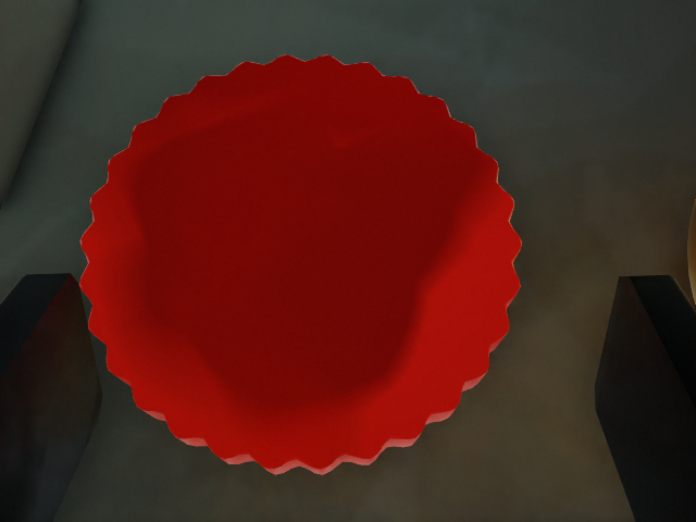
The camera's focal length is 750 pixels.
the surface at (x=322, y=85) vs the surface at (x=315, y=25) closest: The surface at (x=322, y=85)
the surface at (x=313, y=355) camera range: 8.1 centimetres
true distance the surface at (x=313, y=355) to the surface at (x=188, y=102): 3.5 centimetres
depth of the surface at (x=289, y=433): 7.8 centimetres
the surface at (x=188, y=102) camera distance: 9.1 centimetres
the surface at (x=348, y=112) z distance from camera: 9.1 centimetres
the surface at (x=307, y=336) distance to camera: 8.1 centimetres
